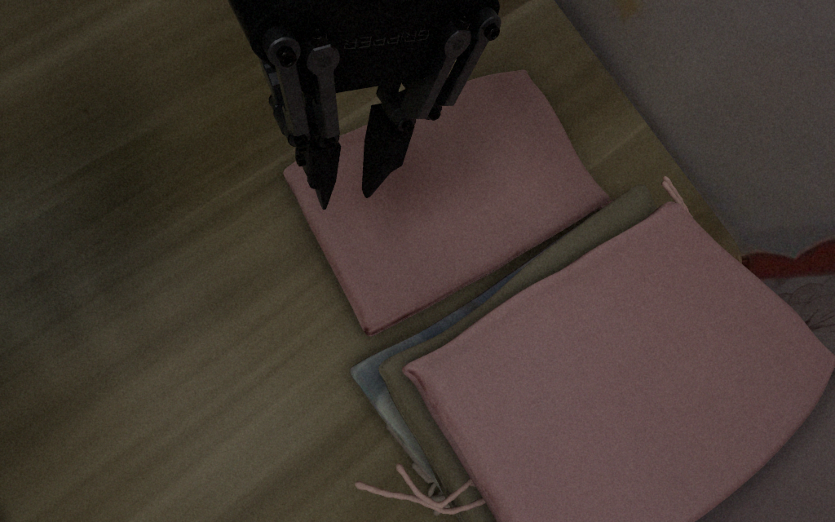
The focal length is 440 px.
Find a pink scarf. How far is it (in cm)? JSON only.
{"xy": [680, 422], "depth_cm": 26.9}
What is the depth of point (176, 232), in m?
0.356
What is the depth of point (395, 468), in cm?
36.0
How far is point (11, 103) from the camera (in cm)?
34.9
